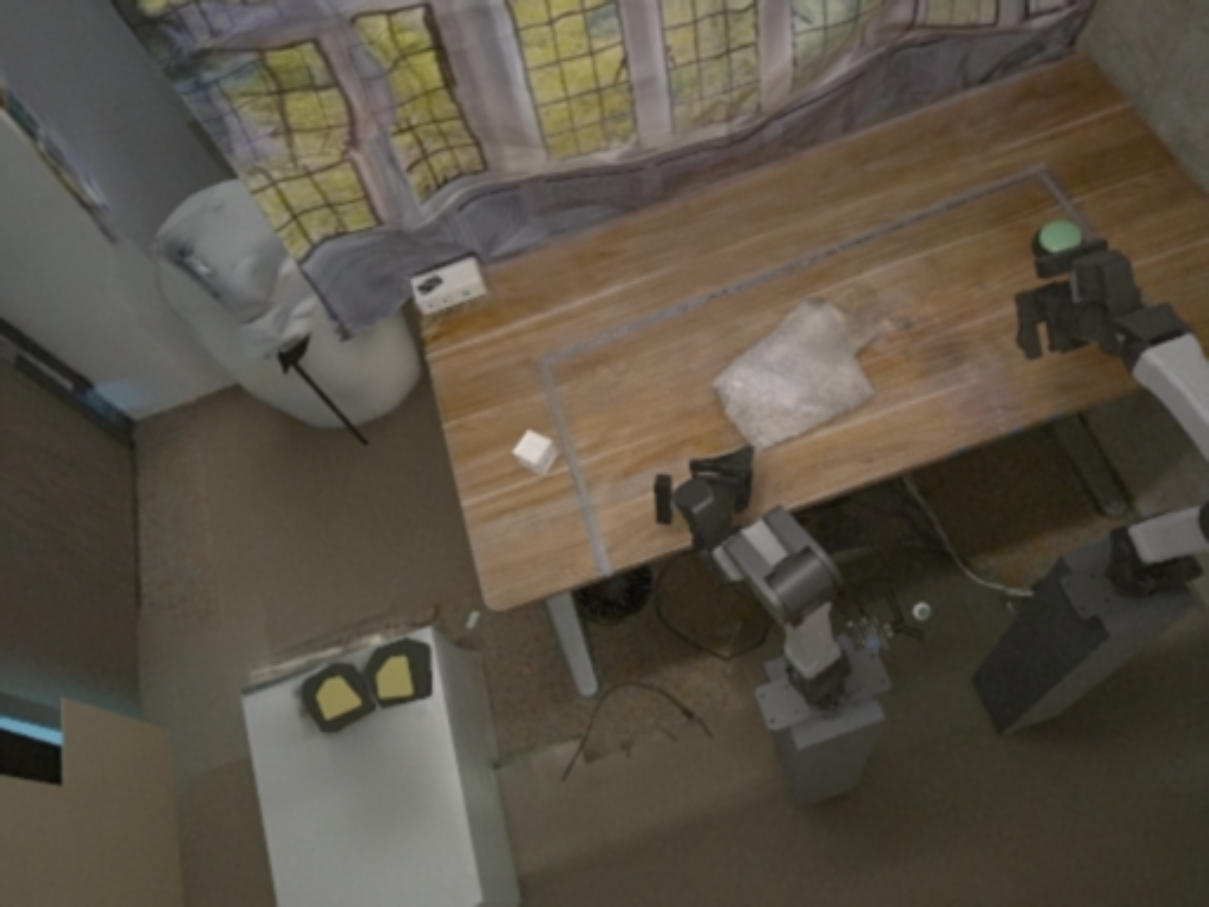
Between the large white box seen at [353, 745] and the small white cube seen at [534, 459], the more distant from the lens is the large white box.
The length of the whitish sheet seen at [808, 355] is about 1.1 ft.
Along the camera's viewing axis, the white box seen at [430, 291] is 6.1 ft out.
